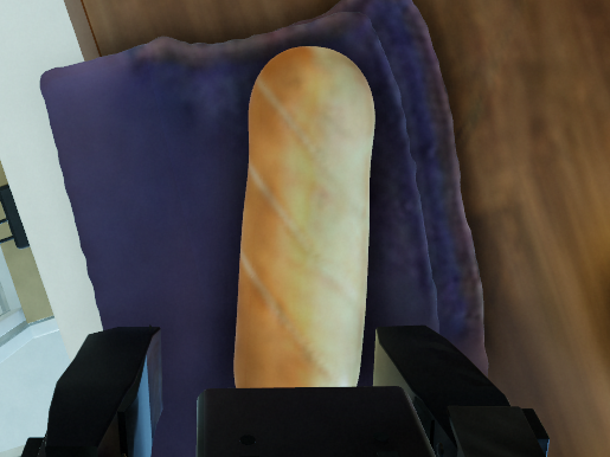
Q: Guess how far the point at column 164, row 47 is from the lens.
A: 8.0 inches
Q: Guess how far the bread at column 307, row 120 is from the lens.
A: 7.2 inches
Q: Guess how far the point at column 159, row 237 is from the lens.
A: 8.2 inches
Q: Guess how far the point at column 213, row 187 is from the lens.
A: 8.2 inches
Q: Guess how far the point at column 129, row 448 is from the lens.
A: 5.5 inches
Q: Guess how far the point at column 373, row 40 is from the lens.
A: 8.1 inches
